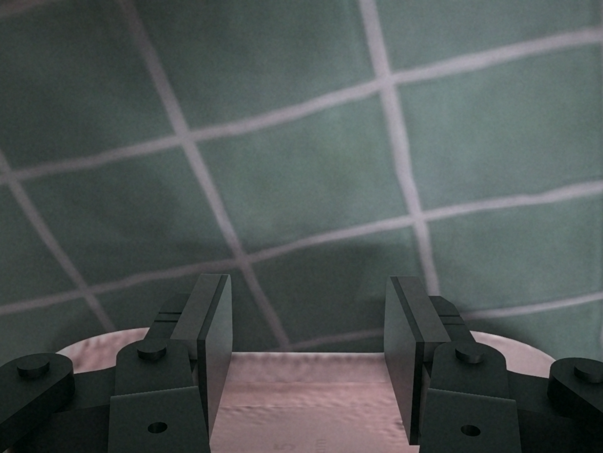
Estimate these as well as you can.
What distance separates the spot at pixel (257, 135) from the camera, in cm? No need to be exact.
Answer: ~15 cm
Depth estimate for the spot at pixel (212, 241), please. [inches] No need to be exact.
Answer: ~7 in
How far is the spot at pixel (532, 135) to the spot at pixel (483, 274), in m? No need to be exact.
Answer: ~0.04 m
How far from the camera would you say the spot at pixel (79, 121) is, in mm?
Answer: ~152 mm
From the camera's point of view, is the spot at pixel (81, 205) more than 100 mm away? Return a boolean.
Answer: True
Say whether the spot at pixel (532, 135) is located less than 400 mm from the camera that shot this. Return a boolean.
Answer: True
